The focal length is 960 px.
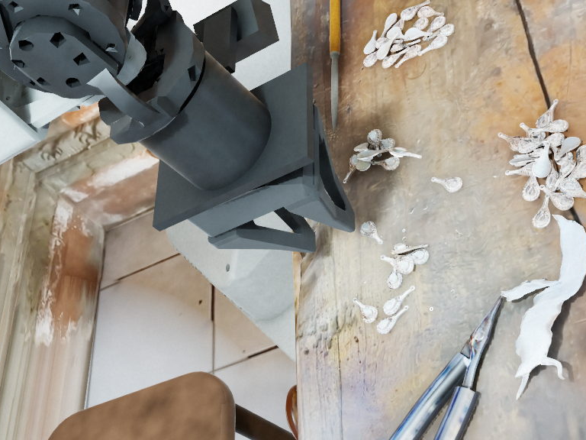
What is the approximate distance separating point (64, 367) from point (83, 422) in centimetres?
70.1

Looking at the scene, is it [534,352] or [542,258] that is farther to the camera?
[542,258]

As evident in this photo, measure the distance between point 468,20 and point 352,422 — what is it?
29.4 cm

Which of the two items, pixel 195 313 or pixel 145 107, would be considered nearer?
pixel 145 107

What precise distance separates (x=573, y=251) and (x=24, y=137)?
11.30 inches

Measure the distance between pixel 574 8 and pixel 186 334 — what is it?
1335 mm

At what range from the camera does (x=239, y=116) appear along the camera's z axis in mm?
483

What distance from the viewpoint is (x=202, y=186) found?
1.657ft

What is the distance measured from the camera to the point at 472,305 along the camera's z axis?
0.534m

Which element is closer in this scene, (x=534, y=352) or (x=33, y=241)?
(x=534, y=352)

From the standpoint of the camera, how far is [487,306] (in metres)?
0.528

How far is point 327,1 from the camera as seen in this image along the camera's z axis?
2.501ft

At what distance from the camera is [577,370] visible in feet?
1.570

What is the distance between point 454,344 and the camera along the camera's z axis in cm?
52.7

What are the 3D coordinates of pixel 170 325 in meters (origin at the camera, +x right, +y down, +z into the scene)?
(-0.238, 0.206, 1.879)

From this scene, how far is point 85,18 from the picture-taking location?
40.9cm

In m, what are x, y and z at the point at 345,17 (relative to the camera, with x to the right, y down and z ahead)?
(0.040, -0.155, 0.739)
